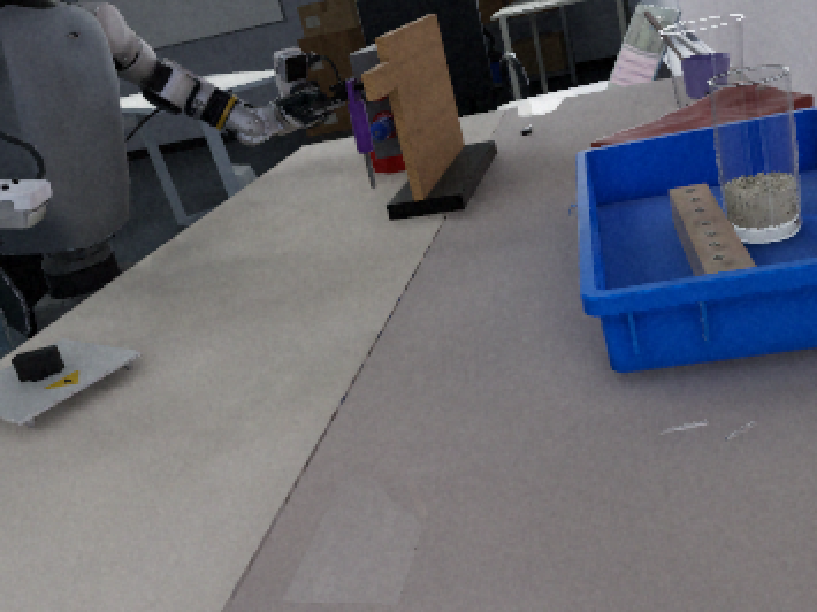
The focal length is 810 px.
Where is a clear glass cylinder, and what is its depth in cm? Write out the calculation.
Pixel: (753, 102)
Opposite edges: (748, 66), (765, 241)
Apparent size = √((765 − 748)² + (241 − 66)²) = 176 px
Real size ≈ 14.2 cm
Distance = focal length × real size ÷ apparent size = 810 × 14.2 ÷ 176 = 65.4 cm
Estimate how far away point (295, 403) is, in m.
0.565
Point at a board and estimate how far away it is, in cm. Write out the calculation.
Pixel: (413, 109)
Opposite edges: (402, 27), (450, 211)
Apparent size = √((450 − 402)² + (211 − 27)²) = 190 px
Real size ≈ 22.0 cm
Distance = focal length × real size ÷ apparent size = 810 × 22.0 ÷ 190 = 93.8 cm
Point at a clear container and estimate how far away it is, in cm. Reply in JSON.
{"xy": [721, 40], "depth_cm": 103.4}
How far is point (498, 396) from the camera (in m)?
0.518
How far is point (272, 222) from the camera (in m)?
1.057
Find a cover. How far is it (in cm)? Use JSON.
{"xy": [63, 369], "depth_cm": 68.4}
